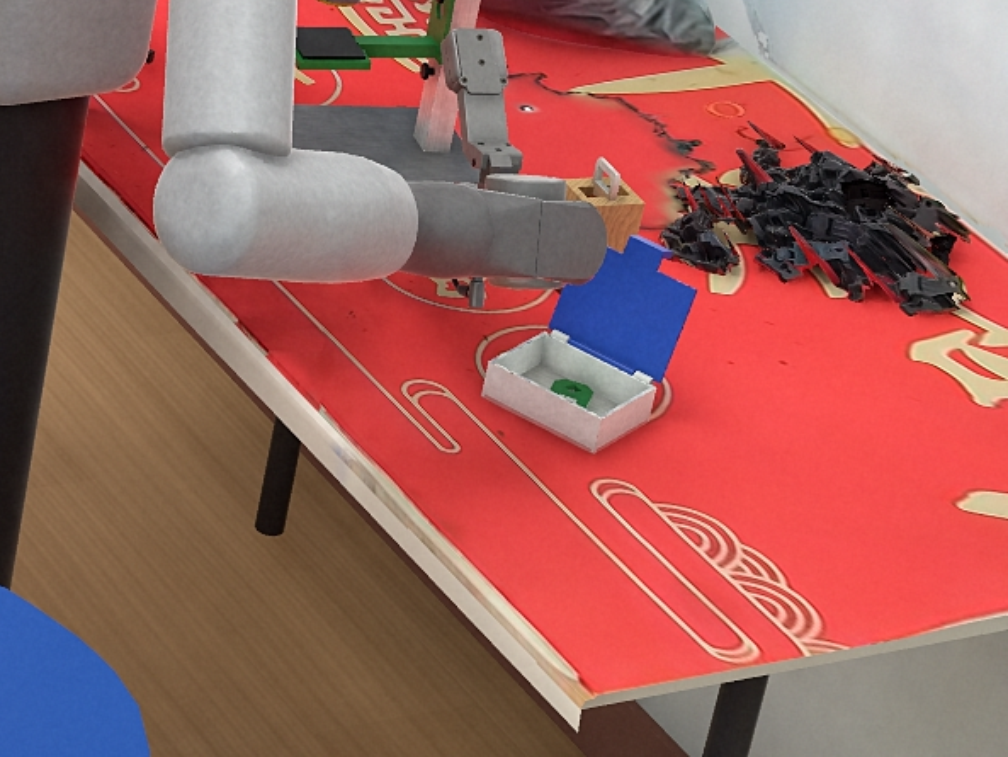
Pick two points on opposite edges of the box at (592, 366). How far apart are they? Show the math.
True size ≈ 14.7 cm
Edges: (535, 423), (679, 282)
Size in the image = √((679 - 535)² + (423 - 282)²) = 202 px
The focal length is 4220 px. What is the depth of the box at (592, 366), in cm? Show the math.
Depth = focal length · true size / size in the image = 4220 · 14.7 / 202 = 307.1 cm
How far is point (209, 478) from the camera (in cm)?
444.9
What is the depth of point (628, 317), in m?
3.076
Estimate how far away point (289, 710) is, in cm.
409.2
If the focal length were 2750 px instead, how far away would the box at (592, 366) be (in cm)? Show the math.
Depth = focal length · true size / size in the image = 2750 · 14.7 / 202 = 200.1 cm
